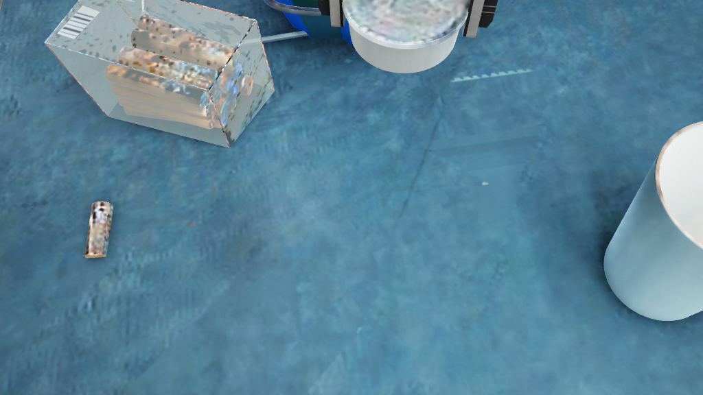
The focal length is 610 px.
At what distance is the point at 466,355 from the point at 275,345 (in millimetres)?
113

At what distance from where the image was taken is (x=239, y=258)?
39.4cm

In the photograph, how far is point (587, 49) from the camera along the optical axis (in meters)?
0.471

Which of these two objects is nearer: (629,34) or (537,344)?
(537,344)

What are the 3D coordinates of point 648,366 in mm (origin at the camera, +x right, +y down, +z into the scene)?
(172, 98, 355)

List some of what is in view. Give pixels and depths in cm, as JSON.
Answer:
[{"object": "box", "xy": [207, 67], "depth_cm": 36.1}]

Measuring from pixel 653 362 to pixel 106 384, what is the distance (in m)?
0.318

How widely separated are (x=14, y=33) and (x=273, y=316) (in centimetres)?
32.5

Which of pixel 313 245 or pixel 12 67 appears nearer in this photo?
pixel 313 245

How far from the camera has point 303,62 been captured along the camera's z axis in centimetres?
47.1

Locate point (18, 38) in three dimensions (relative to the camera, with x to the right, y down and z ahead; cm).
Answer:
(-26.6, -12.7, 49.0)

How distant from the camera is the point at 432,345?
0.364 m

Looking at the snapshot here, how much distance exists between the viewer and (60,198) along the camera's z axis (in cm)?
41.9

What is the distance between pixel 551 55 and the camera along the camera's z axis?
1.536 feet

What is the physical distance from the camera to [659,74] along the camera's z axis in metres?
0.457

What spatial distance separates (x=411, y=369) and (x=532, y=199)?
140 millimetres

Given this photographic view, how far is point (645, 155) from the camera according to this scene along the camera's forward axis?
1.390ft

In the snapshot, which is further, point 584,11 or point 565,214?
point 584,11
